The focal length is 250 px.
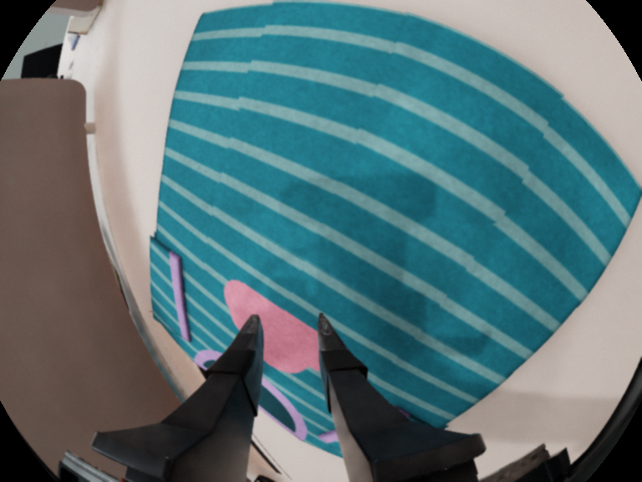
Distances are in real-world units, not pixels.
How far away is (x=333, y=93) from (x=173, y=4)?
0.24 meters

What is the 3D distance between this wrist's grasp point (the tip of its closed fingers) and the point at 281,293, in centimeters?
6.1

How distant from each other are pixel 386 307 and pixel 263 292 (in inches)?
3.40

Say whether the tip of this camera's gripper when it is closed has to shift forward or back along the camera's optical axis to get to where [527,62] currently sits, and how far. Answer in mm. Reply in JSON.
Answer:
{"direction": "back", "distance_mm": 34}

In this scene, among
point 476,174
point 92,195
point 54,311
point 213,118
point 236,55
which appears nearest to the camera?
point 476,174

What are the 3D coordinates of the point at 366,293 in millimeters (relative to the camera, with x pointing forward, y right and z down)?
(139, 26, 30)

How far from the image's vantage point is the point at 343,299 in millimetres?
146

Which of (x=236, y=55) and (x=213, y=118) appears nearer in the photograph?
(x=236, y=55)

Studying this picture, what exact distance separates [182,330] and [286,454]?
241 mm

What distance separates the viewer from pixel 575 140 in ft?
0.22

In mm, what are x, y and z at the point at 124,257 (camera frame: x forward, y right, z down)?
(285, -292, 24)

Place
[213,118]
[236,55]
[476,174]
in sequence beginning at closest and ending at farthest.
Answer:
[476,174] < [236,55] < [213,118]

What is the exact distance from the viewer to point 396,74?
0.10 metres

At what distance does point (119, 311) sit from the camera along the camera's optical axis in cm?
27.4

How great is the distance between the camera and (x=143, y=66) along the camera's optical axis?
17.6cm

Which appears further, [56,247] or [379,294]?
[56,247]

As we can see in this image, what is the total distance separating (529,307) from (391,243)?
9.1 centimetres

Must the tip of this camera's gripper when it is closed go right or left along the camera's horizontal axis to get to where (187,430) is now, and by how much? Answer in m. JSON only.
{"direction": "left", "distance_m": 0.022}

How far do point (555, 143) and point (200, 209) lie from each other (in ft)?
0.76

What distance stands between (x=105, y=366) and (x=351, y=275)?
14.76 inches

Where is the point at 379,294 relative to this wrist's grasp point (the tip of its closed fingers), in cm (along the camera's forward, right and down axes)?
(3.1, 4.8, -0.9)

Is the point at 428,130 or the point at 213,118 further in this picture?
the point at 213,118

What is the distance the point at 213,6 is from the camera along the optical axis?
12.7 cm

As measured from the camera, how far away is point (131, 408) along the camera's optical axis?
0.24 m

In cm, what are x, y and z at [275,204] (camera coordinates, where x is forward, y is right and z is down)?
(14.6, -2.7, -2.2)

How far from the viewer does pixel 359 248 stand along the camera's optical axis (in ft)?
0.44

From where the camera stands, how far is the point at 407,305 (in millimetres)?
131
